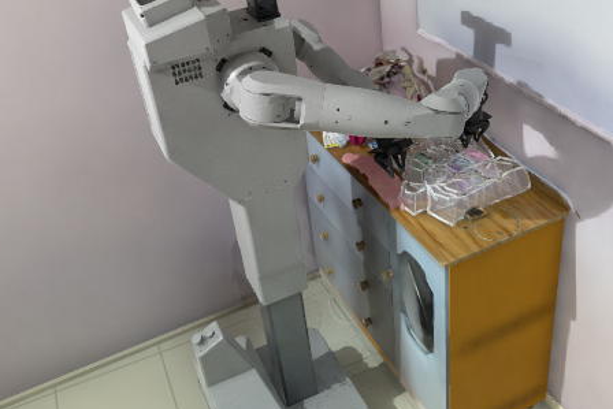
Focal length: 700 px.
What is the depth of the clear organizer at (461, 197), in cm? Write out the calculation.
Actual size ≈ 34.5 cm
Edge pixels: (426, 211), (526, 170)
Size in pixels = sqrt((526 - 426)^2 + (211 - 170)^2) = 108 px
Distance = focal length * actual size / size in pixels = 700 * 34.5 / 108 = 223.6 cm
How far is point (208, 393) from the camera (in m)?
2.264
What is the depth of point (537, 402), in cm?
255.2
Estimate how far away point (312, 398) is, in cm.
246.3
